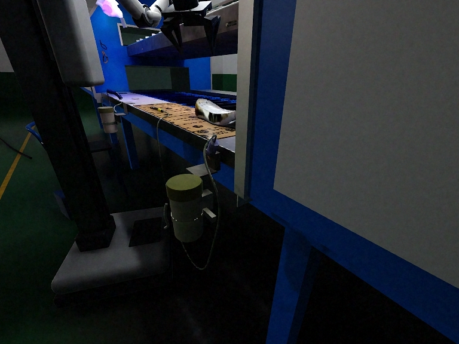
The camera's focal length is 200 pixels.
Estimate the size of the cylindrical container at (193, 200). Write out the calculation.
Physical size: about 15.0 cm
Edge pixels: (186, 173), (198, 238)
Size in pixels = sqrt((198 - 186)^2 + (238 - 173)^2) = 66 px
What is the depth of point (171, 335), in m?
0.822
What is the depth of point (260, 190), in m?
0.332
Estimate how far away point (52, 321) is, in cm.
86.6
